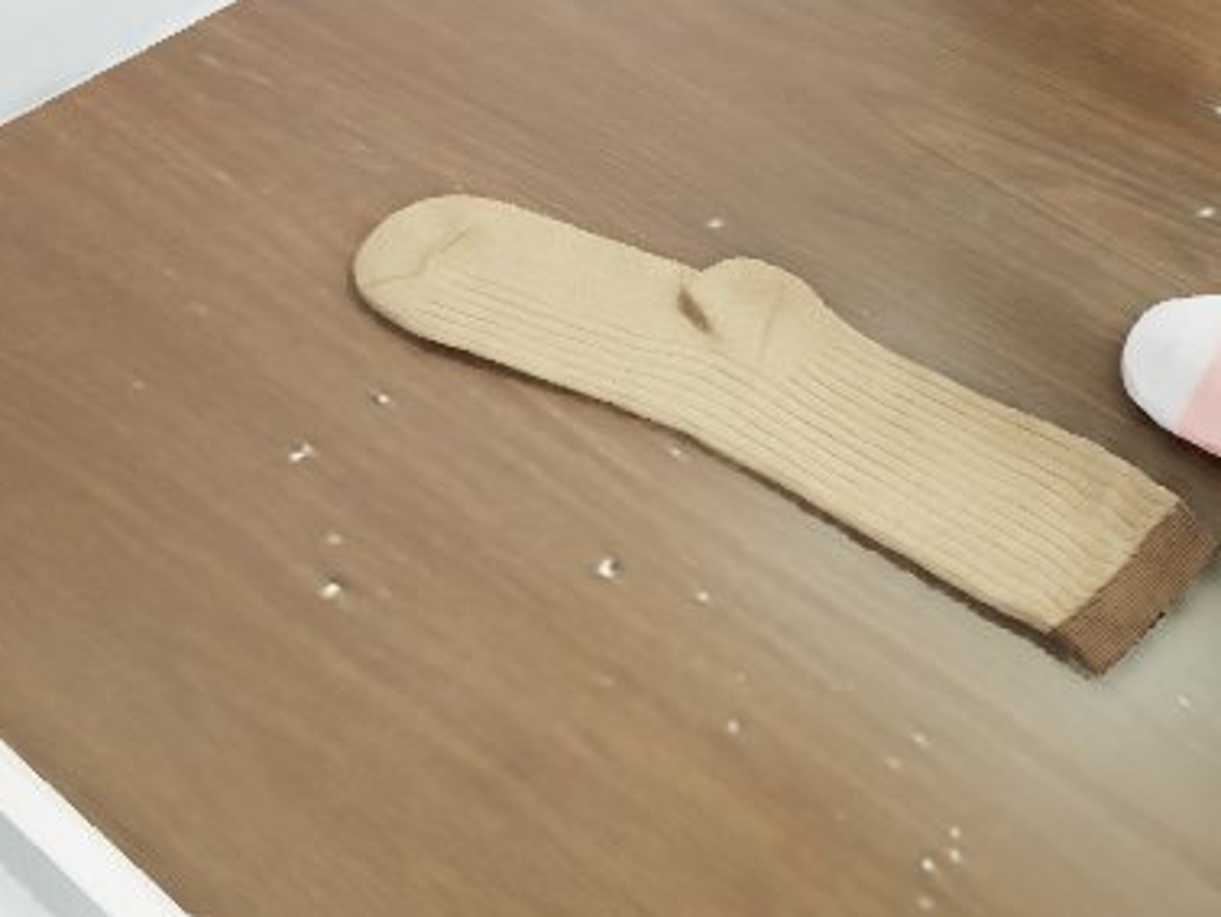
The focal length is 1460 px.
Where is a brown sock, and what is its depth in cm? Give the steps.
Position in the image: (882, 435)
Endpoints: (411, 207), (1178, 593)
Size in pixels = sqrt((1178 - 411)**2 + (593 - 207)**2) = 859 px
Actual size ~ 31.1 cm
Distance = focal length * actual size / size in pixels = 1460 * 31.1 / 859 = 52.9 cm
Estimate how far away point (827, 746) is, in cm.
42.8
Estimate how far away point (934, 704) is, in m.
0.438
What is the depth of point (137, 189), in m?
0.564
